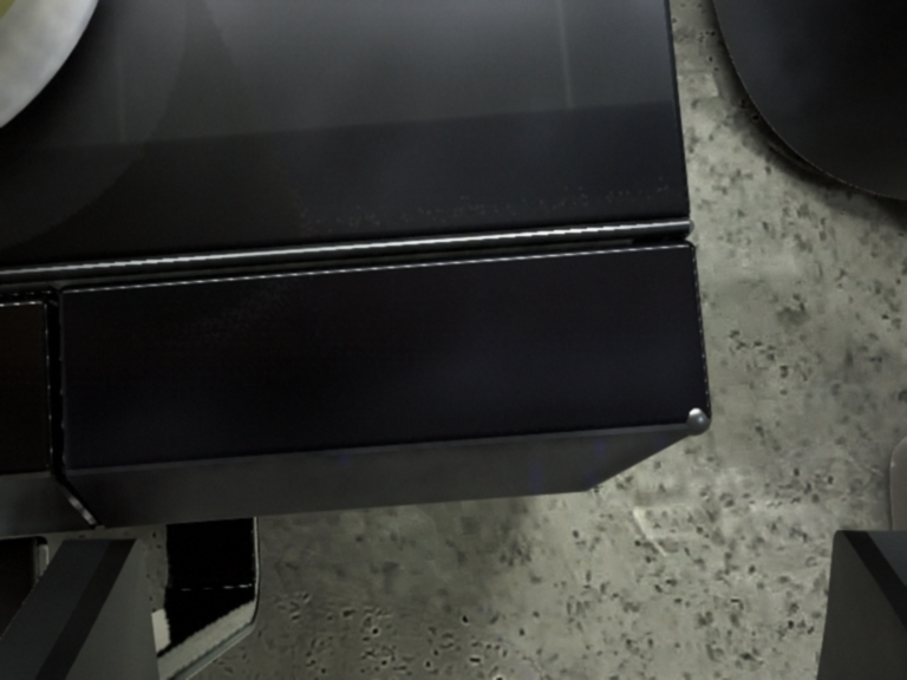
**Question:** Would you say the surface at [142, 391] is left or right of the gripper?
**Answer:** Relative to the gripper, the surface at [142, 391] is on the left.

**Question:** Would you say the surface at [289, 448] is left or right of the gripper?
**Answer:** Relative to the gripper, the surface at [289, 448] is on the left.

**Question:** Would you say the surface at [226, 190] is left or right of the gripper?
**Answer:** Relative to the gripper, the surface at [226, 190] is on the left.

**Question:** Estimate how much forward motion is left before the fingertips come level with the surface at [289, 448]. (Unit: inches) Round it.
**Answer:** Looking down the gripper's axis, the fingertips are behind the surface at [289, 448] by 1 inch.

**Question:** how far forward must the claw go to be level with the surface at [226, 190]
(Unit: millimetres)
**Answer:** Looking down the gripper's axis, the fingertips are behind the surface at [226, 190] by 44 millimetres.

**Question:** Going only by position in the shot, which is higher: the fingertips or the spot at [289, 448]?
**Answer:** The spot at [289, 448] is higher in the shot.

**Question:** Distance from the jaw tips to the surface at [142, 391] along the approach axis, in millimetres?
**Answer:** For the fingertips to be even with the surface at [142, 391], the arm must advance 31 millimetres.

